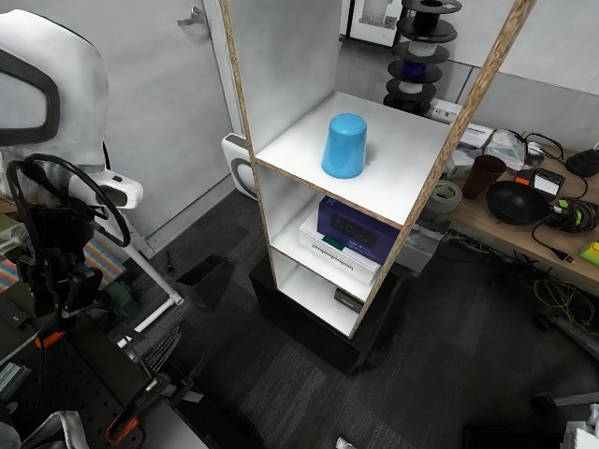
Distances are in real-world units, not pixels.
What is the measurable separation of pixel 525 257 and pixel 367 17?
4.860ft

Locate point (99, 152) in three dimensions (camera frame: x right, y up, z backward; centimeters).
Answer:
(-23.7, 8.6, -31.5)

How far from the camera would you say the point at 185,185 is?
5.776 feet

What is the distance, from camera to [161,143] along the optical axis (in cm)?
147.9

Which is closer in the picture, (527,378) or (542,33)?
(542,33)

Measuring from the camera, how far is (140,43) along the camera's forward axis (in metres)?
1.175

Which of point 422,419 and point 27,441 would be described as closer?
point 27,441

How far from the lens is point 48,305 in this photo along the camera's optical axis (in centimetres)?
36.9

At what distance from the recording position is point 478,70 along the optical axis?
1.122 metres

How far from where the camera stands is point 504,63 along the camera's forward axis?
41.65 inches

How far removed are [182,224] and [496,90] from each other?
1809mm

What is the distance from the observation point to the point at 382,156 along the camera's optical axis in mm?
493

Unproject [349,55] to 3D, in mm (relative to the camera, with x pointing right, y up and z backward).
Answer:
(256, 872, -1397)

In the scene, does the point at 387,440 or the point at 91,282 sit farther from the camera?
the point at 387,440

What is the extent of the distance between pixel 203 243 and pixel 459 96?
1568 millimetres

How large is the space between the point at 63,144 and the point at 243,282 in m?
1.323

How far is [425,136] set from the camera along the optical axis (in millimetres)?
529
